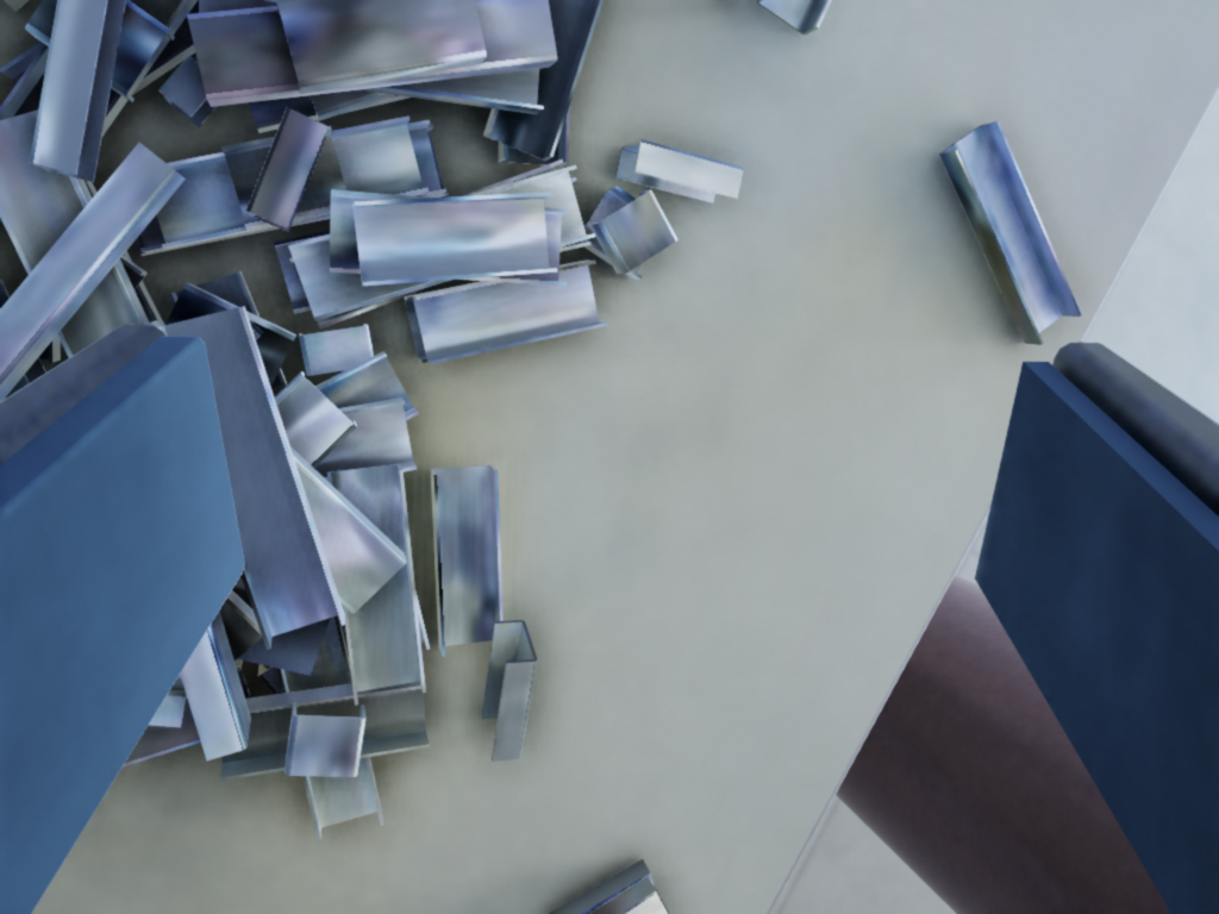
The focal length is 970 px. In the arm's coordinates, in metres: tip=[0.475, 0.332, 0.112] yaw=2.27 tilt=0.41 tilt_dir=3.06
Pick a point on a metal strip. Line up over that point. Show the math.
Metal strip: pixel (1018, 263)
Spot straight below the gripper: (433, 357)
Offset right in the picture ≈ 0.134 m
Offset up in the picture ≈ 0.022 m
Picture right, in the arm's axes = (cos(yaw), sin(yaw)) = (cos(2.27), sin(2.27)) = (-0.644, 0.765)
Picture up, in the arm's axes = (-sin(yaw), cos(yaw)) = (-0.765, -0.644)
Move = offset right · picture right + offset up · picture up = 0.134 · (-0.644, 0.765) + 0.022 · (-0.765, -0.644) = (-0.103, 0.088) m
Goal = tip + move = (0.475, 0.332) + (-0.103, 0.088) = (0.372, 0.420) m
Length of the move = √((-0.103)² + 0.088²) = 0.135 m
Already lined up (within 0.02 m)? 0.135 ≥ 0.02, so no
